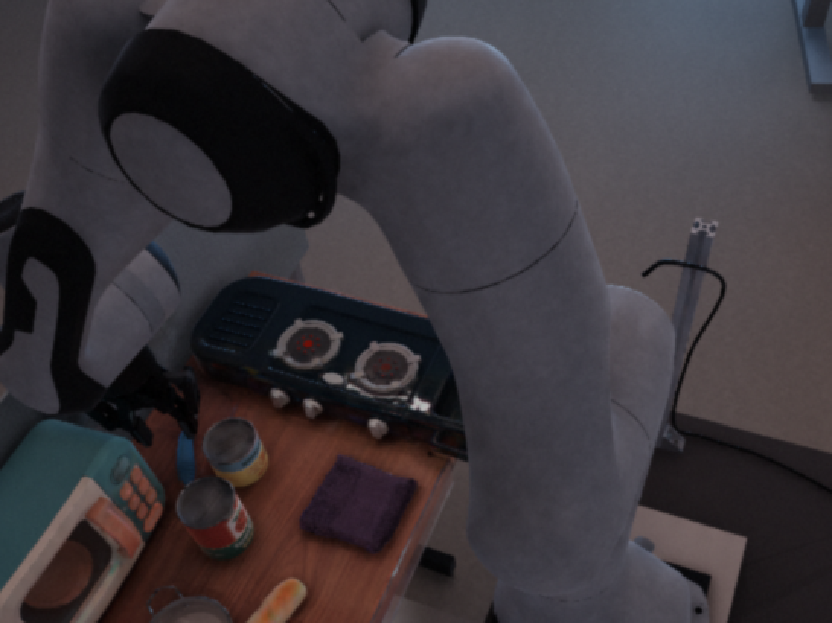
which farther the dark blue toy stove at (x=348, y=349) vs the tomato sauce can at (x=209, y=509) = The dark blue toy stove
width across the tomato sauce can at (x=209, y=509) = 6.4 centimetres
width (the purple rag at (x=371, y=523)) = 10.7 centimetres
